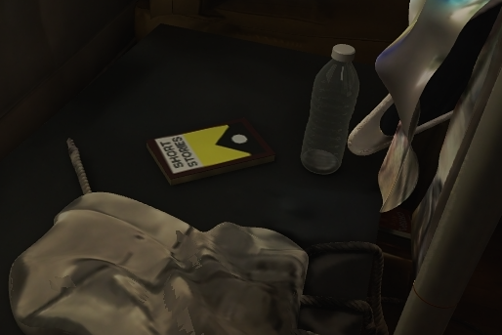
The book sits 32.3 in from the camera.
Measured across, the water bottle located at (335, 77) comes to 2.2 in.
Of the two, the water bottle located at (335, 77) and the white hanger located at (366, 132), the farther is the water bottle.
